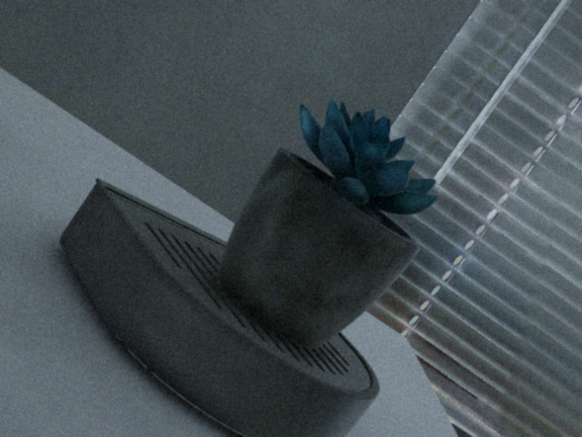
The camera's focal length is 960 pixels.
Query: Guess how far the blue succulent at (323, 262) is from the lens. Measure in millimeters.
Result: 316
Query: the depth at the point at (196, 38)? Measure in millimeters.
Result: 991
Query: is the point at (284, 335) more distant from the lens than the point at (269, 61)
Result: Nope.
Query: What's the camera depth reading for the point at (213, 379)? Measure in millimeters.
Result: 298
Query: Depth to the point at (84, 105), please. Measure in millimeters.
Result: 999
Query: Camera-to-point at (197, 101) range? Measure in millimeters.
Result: 1003
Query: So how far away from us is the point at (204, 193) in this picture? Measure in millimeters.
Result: 1021
